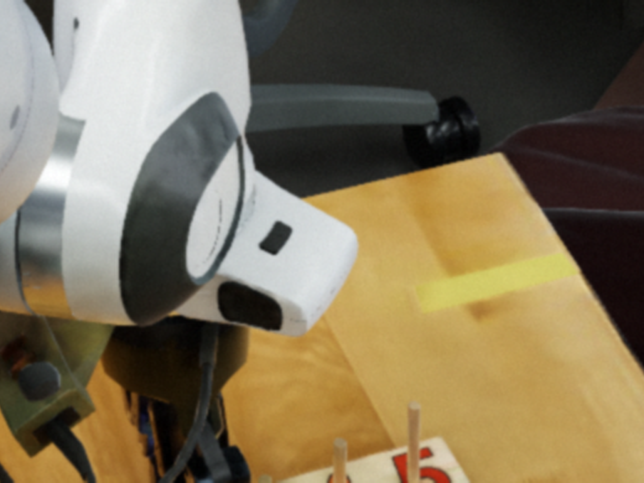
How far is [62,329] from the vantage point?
141.7cm

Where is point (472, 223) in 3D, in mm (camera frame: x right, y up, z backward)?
(87, 10, -1789)

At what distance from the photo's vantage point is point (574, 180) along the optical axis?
287.0 cm

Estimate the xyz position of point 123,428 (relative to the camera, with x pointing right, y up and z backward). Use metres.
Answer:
(-0.106, -0.100, -1.660)

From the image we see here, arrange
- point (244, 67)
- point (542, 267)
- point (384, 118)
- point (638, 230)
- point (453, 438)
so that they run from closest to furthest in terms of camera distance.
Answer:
1. point (244, 67)
2. point (453, 438)
3. point (542, 267)
4. point (638, 230)
5. point (384, 118)

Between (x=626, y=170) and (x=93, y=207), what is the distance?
1661 millimetres

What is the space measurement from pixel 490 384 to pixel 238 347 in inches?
9.89

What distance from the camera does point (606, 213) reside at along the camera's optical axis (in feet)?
9.089

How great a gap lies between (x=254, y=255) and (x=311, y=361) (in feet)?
0.981

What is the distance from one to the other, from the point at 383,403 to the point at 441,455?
0.064m

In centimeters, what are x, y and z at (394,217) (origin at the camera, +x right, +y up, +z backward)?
(4.2, 1.4, -179.6)

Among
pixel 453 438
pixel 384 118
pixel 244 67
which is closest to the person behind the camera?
pixel 244 67

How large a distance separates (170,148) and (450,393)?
42.0cm

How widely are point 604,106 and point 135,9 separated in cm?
184.6

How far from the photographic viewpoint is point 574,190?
112.59 inches

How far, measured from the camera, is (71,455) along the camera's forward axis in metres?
1.370

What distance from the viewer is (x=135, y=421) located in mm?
1535

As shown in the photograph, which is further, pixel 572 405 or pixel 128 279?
pixel 572 405

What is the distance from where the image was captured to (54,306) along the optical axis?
4.286 feet

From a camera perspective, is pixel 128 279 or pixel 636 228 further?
pixel 636 228

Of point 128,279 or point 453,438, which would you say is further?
point 453,438

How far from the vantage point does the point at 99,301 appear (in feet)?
4.250

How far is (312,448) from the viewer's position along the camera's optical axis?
164.2 cm
